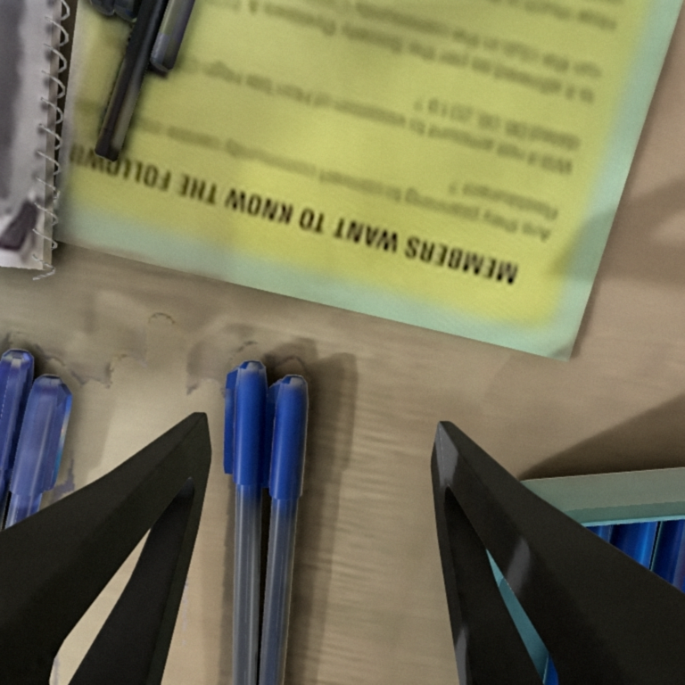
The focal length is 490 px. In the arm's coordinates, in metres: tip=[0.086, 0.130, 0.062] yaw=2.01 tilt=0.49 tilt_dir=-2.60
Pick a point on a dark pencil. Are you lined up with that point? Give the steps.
Dark pencil: at (154, 13)
Where the gripper would land: (334, 392)
Error right in the image ≈ -0.063 m
Error up in the image ≈ 0.122 m
Image right, in the arm's axes = (cos(yaw), sin(yaw)) = (cos(2.01), sin(2.01)) = (-0.425, 0.905)
Image up, in the arm's axes = (-sin(yaw), cos(yaw)) = (-0.905, -0.425)
Move = error right · image right + error up · image up = -0.063 · (-0.425, 0.905) + 0.122 · (-0.905, -0.425) = (-0.084, -0.109) m
Target = tip + move = (0.086, 0.130) + (-0.084, -0.109) = (0.002, 0.021) m
Length of the move = √((-0.084)² + (-0.109)²) = 0.138 m
Lined up (within 0.02 m)? 0.138 ≥ 0.02, so no
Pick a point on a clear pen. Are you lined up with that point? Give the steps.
Clear pen: at (276, 581)
Where the gripper would land: (334, 392)
Error right in the image ≈ -0.018 m
Error up in the image ≈ -0.064 m
Image right, in the arm's axes = (cos(yaw), sin(yaw)) = (cos(2.01), sin(2.01)) = (-0.425, 0.905)
Image up, in the arm's axes = (-sin(yaw), cos(yaw)) = (-0.905, -0.425)
Move = error right · image right + error up · image up = -0.018 · (-0.425, 0.905) + (-0.064) · (-0.905, -0.425) = (0.066, 0.011) m
Target = tip + move = (0.086, 0.130) + (0.066, 0.011) = (0.152, 0.141) m
Length of the move = √(0.066² + 0.011²) = 0.067 m
Lined up (within 0.02 m)? 0.067 ≥ 0.02, so no
